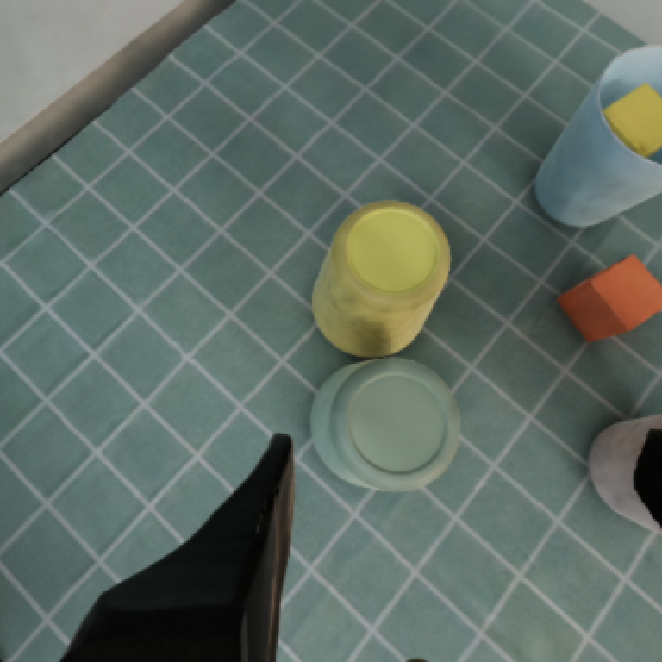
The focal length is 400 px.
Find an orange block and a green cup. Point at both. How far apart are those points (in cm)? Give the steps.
Orange block: pixel (628, 297), depth ≈ 23.5 cm
Green cup: pixel (381, 421), depth ≈ 17.2 cm
Difference in the image plane ≈ 16.4 cm
Depth difference = 23.5 - 17.2 = 6.3 cm
Total distance = sqrt(difference in the image plane^2 + depth difference^2) = sqrt(16.4^2 + 6.3^2) = 17.6 cm
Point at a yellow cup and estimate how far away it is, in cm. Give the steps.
Position in the image: (362, 309)
Edges: (327, 252), (432, 305)
Size in pixels = sqrt((432 - 327)^2 + (305 - 252)^2) = 118 px
Actual size ≈ 5.8 cm
Depth = focal length * actual size / size in pixels = 400 * 5.8 / 118 = 19.7 cm
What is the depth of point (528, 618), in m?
0.229
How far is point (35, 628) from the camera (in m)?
0.226
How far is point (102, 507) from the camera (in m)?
0.240
